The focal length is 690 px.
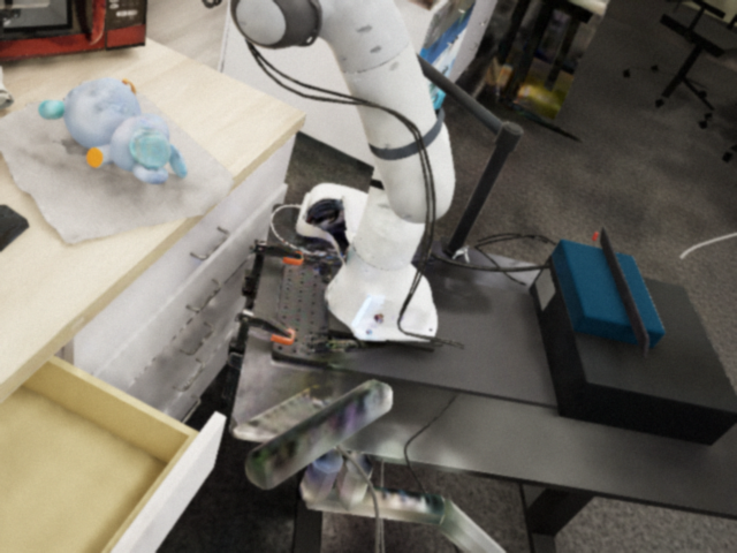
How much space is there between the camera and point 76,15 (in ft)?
4.69

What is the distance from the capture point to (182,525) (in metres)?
1.73

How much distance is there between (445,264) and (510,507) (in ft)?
2.91

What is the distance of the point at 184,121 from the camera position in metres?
1.46

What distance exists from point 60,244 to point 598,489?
1004mm

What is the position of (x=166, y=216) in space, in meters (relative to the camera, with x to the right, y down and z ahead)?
(-0.359, -0.107, 1.231)

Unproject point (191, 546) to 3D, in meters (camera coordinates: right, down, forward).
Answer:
(-0.434, 0.663, 1.698)

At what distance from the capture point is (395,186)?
101.5 cm

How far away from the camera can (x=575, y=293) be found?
4.436 feet

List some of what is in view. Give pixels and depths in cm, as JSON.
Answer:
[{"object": "thin black slab", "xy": [644, 348], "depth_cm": 125.7}, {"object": "blue case", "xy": [594, 317], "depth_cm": 130.3}, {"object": "blue plush toy", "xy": [118, 123], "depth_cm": 121.8}]

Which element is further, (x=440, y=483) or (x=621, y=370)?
(x=440, y=483)

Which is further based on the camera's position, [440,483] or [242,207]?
[440,483]

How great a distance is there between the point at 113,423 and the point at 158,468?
0.10 metres

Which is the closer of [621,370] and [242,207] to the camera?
[621,370]

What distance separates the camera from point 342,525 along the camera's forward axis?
1.85 meters

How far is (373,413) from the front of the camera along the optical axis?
0.68 metres

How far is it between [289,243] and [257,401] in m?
0.41

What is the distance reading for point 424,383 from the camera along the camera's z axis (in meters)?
1.27
